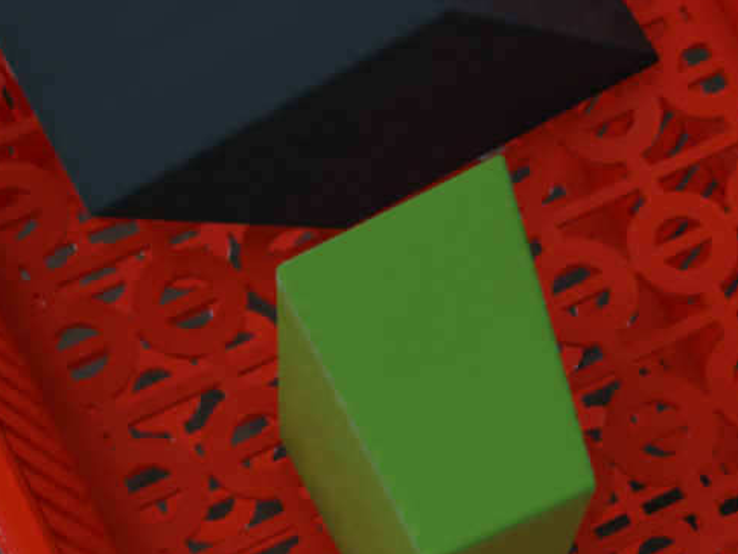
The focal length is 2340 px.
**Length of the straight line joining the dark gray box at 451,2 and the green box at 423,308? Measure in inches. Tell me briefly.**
approx 3.6 in

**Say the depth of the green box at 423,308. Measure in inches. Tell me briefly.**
Looks like 15.2 in.

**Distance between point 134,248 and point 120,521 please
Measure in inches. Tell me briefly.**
Straight line: 2.3 in.

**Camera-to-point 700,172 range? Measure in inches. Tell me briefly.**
23.5 in from the camera.

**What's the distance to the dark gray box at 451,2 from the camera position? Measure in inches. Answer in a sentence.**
The depth is 17.9 in.

